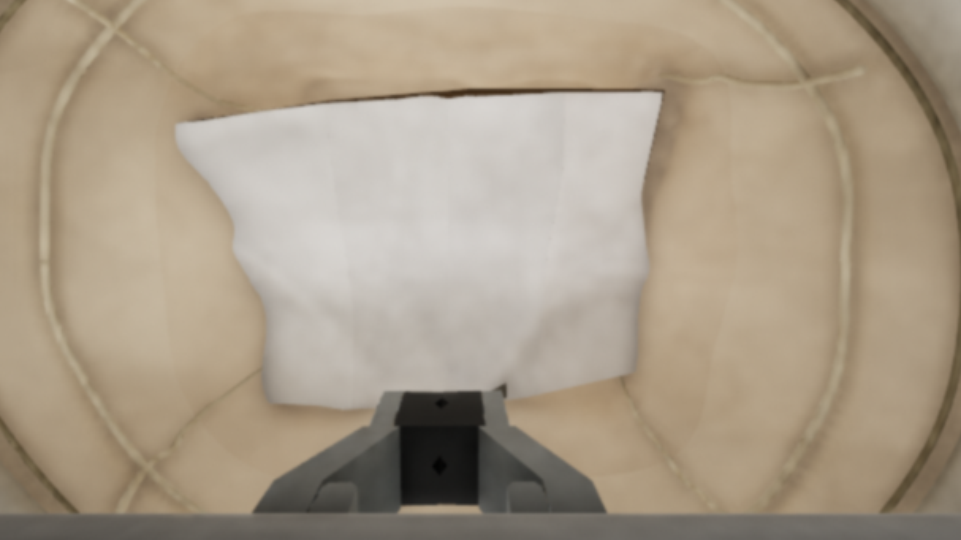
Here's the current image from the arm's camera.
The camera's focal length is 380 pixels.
Taken left-right from the claw, the white sheet near (x=461, y=287) is located 0.004 meters to the right.
The gripper-frame move from the fingertips to the point at (x=762, y=119) is 0.120 meters to the right, 0.085 meters up and 0.058 meters forward.
The approach-axis offset between the TCP and the white sheet near (x=461, y=287) is 0.149 meters.
To face the point at (x=787, y=448) head-on, the hand should translate 0.123 meters to the right and 0.035 meters down.
Lining up the fingers on the point at (x=456, y=105) means moving them 0.002 meters to the right and 0.105 meters up.
The gripper's remaining advance to be level with the point at (x=787, y=448) is 0.037 meters.
